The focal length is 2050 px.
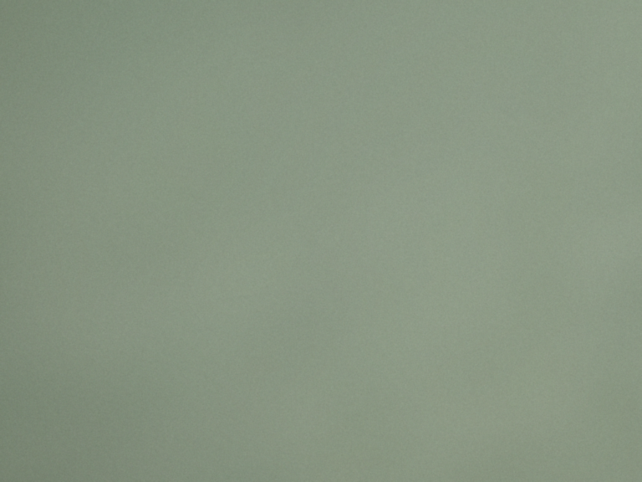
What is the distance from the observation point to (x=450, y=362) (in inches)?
83.93

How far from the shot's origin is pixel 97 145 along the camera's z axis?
1.870 meters

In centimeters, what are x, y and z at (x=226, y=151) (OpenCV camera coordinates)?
(-8.9, -8.4, 192.3)

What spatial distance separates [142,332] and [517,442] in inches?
18.48

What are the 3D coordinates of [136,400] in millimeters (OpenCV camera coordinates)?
(-180, 156, 2005)

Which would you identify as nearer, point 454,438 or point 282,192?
point 282,192

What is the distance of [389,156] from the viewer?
1.994 m

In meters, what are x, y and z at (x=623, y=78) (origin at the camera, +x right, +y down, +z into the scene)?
(0.303, -0.163, 2.059)

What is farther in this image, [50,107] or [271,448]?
[271,448]

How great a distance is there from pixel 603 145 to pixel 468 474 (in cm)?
39.1

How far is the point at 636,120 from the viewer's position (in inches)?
82.19

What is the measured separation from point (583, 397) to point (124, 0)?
720 millimetres

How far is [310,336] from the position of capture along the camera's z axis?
2.050 meters

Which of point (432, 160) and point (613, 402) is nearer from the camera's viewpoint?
point (432, 160)

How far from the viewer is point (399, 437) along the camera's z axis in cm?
214.9

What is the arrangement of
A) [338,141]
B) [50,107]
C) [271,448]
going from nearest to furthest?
[50,107]
[338,141]
[271,448]

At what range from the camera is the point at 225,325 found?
79.00 inches

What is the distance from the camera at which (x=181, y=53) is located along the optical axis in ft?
6.109

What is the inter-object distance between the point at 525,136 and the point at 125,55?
434 mm

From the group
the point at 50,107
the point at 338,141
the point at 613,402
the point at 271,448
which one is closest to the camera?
the point at 50,107

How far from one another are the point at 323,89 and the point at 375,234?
0.568 feet

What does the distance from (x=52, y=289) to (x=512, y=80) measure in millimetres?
492

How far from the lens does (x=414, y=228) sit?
204.1 cm
